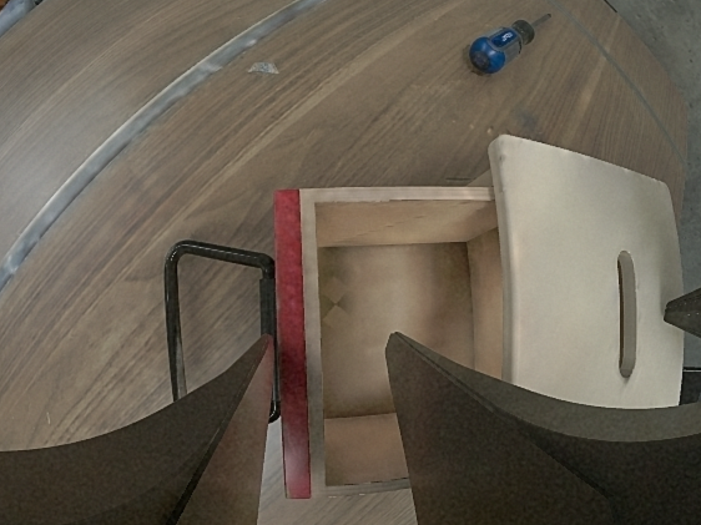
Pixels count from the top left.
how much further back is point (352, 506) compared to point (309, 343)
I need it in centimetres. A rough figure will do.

Something like 8 cm.

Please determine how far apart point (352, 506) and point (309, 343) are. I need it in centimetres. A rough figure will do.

16 cm or so.

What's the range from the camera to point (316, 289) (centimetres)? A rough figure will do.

12 cm.

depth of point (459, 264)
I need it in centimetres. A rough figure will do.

Looks like 21 cm.

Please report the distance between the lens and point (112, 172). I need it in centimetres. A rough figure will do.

I'd estimate 19 cm.

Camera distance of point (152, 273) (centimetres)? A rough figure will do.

Roughly 19 cm.

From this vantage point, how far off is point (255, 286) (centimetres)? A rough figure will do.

I'd estimate 20 cm.

